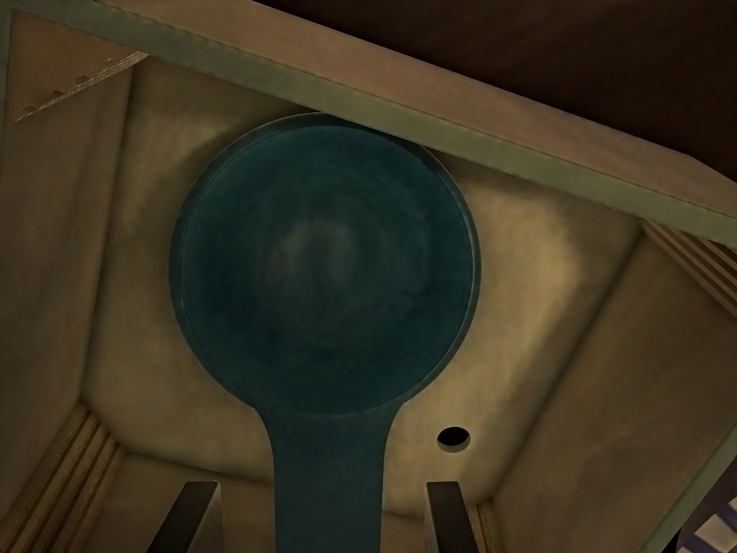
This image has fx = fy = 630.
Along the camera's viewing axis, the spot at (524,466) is 0.179 metres out.
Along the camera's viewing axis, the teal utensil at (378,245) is 0.149 metres out.
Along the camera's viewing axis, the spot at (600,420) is 0.150 metres out.
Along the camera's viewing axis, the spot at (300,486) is 0.126 metres out.
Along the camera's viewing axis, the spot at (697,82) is 0.144 metres out.
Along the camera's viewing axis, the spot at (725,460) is 0.114 metres out.
